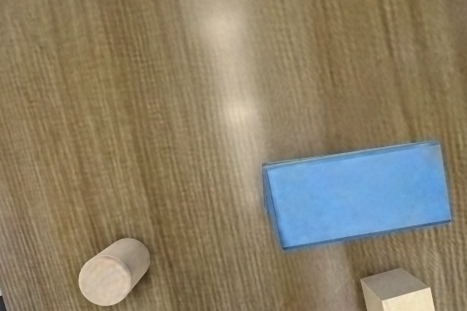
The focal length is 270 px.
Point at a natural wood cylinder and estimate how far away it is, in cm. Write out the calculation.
Pixel: (116, 262)
Edges: (97, 254), (132, 288)
Size in the image = √((132 − 97)² + (288 − 254)²) = 49 px
Real size ≈ 2.7 cm
Distance = focal length × real size / size in the image = 270 × 2.7 / 49 = 14.9 cm
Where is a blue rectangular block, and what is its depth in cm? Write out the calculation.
Pixel: (330, 194)
Edges: (269, 209), (445, 180)
Size in the image = √((445 − 269)² + (209 − 180)²) = 178 px
Real size ≈ 6.0 cm
Distance = focal length × real size / size in the image = 270 × 6.0 / 178 = 9.1 cm
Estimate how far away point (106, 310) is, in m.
0.179
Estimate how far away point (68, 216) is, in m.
0.175
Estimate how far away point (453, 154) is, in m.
0.180
